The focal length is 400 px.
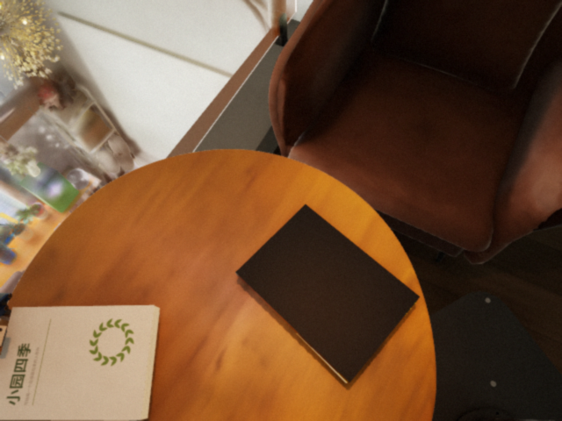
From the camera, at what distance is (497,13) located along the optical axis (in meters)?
1.069

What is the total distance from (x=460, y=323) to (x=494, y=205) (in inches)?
13.07

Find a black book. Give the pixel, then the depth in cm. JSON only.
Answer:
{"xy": [336, 296], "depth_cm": 61.5}

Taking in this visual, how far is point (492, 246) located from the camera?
109.5 cm

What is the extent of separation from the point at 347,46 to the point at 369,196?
0.480 metres

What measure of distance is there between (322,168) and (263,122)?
460 millimetres

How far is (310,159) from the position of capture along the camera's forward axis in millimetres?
1179

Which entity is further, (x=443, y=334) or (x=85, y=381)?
(x=443, y=334)

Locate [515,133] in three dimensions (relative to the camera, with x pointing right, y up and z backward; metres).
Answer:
(0.680, 0.222, -1.165)

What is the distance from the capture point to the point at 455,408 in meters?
0.884

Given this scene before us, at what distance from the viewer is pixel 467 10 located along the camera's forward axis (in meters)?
1.098

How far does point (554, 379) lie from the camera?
35.42 inches

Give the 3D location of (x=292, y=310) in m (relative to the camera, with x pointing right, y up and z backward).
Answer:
(0.018, -0.151, -0.609)

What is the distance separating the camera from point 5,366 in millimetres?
568

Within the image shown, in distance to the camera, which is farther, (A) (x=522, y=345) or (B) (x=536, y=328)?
(B) (x=536, y=328)

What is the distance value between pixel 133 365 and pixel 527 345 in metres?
0.867

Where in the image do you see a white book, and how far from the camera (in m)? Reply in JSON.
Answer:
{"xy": [46, 342], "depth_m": 0.577}

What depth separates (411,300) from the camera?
607mm

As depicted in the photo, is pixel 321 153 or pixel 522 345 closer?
pixel 522 345
